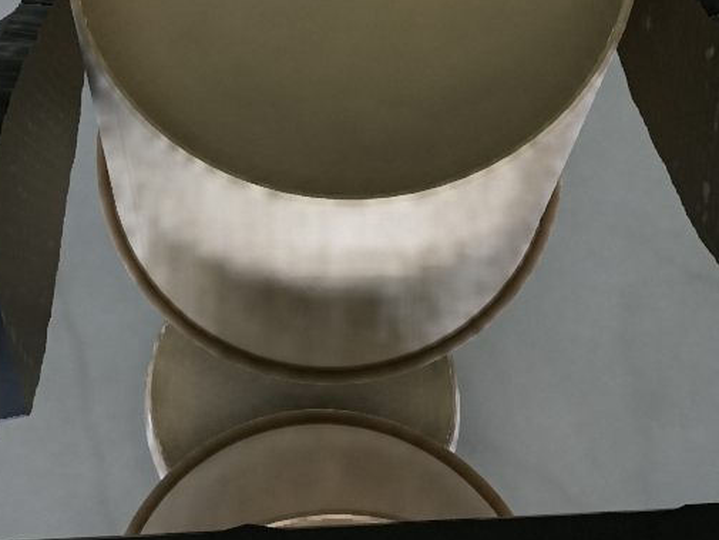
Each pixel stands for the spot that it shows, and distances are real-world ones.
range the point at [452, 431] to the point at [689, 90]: 10.4 centimetres
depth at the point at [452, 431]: 19.7 centimetres
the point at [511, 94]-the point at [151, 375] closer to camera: The point at [511, 94]
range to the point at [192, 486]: 16.7 centimetres
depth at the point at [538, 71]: 10.3 centimetres
